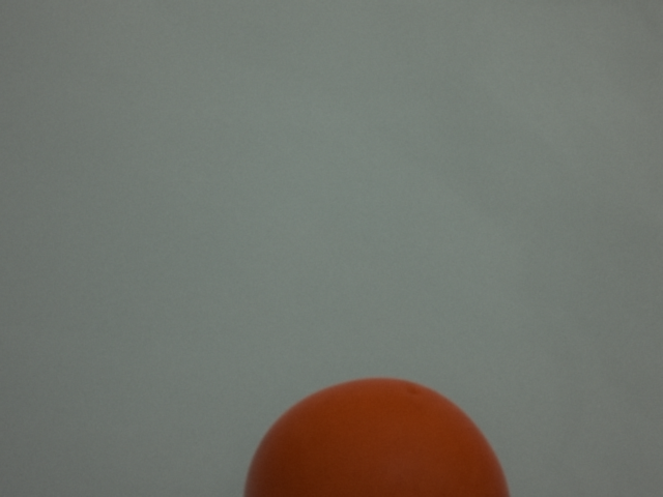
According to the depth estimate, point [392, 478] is 365 mm from the camera.
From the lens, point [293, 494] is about 370 mm away.
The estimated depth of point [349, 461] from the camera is 367 mm.
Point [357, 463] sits 367 mm from the camera.
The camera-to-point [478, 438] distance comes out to 386 mm.
